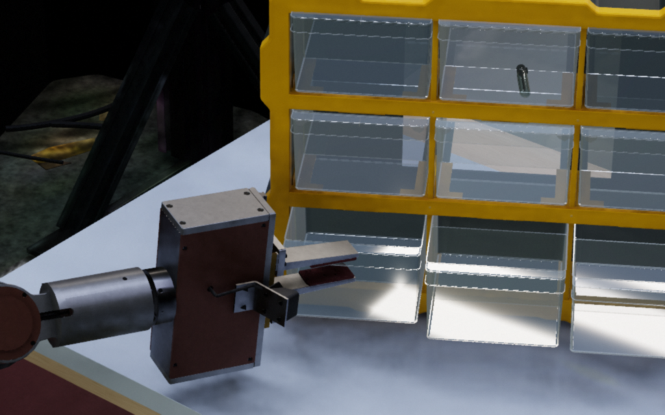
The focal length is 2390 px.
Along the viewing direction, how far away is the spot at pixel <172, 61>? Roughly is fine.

~11 feet.

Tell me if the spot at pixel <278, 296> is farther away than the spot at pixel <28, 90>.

No.

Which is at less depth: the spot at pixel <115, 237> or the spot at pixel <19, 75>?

The spot at pixel <115, 237>.

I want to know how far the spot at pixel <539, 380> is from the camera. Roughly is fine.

~7 feet.

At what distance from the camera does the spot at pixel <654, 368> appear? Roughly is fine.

~7 feet.

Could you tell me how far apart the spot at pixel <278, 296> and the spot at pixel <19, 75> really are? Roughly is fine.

~6 feet.

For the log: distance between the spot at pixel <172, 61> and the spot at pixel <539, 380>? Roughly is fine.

~5 feet.

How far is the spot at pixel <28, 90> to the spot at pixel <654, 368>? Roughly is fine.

~6 feet.

